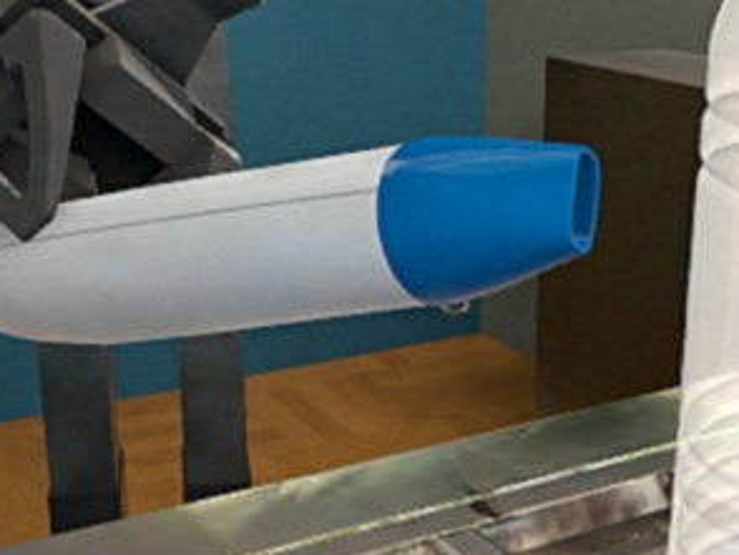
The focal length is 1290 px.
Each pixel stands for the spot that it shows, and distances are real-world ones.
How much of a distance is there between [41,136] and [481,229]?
0.178 m

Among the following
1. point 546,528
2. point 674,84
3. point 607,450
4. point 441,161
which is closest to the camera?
point 441,161

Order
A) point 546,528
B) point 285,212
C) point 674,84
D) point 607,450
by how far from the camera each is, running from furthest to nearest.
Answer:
1. point 674,84
2. point 607,450
3. point 546,528
4. point 285,212

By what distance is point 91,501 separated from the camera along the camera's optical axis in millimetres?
944

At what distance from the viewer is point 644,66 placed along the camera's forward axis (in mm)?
2126

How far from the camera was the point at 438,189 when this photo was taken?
335 mm

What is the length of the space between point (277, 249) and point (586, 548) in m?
0.462

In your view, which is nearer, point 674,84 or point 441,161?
point 441,161

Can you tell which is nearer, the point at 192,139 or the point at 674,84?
the point at 192,139

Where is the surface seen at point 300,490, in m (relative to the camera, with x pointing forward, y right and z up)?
(0.763, -0.041, -0.126)

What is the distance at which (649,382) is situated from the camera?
210.6cm

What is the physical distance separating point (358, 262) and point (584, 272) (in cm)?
191.5

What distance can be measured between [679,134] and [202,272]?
168.0 centimetres

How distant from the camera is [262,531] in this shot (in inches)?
28.14

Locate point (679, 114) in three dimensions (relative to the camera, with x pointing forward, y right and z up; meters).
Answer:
(1.959, 0.474, 0.250)

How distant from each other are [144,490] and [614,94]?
105.6cm

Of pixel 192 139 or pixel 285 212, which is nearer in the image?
pixel 285 212

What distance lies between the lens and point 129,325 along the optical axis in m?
0.424

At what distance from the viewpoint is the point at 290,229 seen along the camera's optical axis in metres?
0.361

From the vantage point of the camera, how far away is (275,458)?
2.413 metres

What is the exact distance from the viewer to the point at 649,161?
80.16 inches

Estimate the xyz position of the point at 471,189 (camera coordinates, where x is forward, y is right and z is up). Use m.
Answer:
(0.332, 0.026, 0.023)

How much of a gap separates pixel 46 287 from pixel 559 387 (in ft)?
6.497
